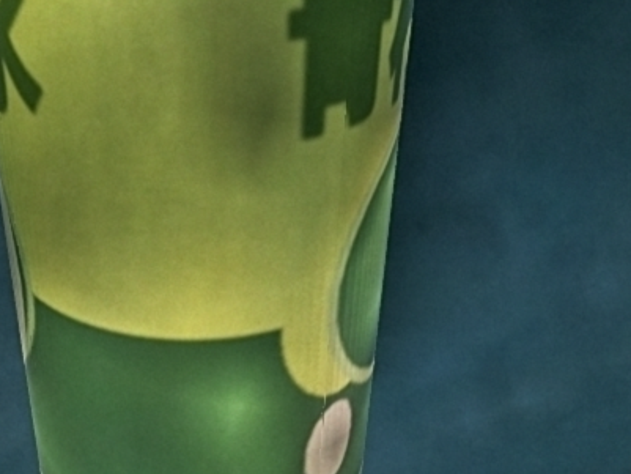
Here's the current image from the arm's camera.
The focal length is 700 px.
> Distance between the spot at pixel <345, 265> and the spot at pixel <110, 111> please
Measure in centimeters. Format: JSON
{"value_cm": 3.8}
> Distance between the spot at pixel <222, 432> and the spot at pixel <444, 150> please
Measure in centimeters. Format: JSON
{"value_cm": 7.2}
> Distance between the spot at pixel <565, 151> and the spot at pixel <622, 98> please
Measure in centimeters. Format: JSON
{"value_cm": 1.4}
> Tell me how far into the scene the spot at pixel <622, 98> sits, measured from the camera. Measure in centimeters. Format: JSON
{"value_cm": 13.5}
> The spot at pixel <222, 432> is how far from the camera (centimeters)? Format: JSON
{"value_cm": 9.8}
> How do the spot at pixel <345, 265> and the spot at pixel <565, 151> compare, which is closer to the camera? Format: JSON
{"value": "spot at pixel <345, 265>"}
